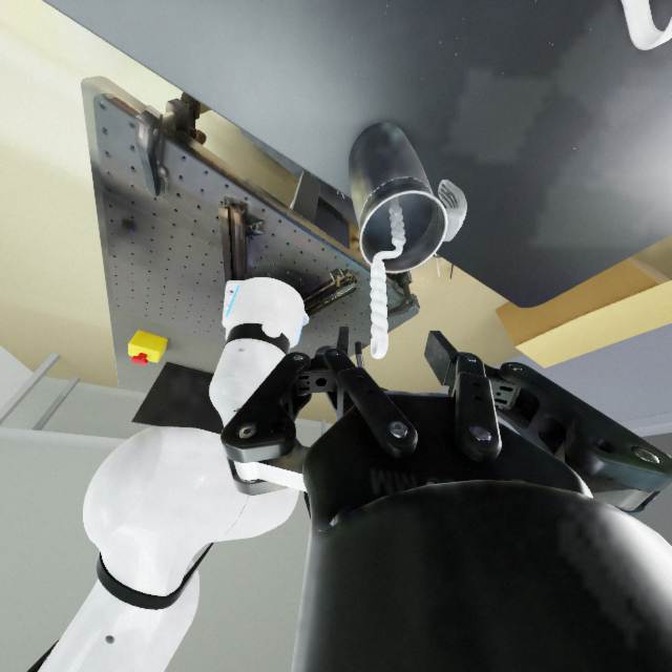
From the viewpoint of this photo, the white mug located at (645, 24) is 22 cm away.
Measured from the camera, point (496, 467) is 7 cm away.
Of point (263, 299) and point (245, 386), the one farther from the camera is point (263, 299).
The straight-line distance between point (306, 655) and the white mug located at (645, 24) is 50 cm.
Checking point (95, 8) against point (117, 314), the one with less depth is point (95, 8).
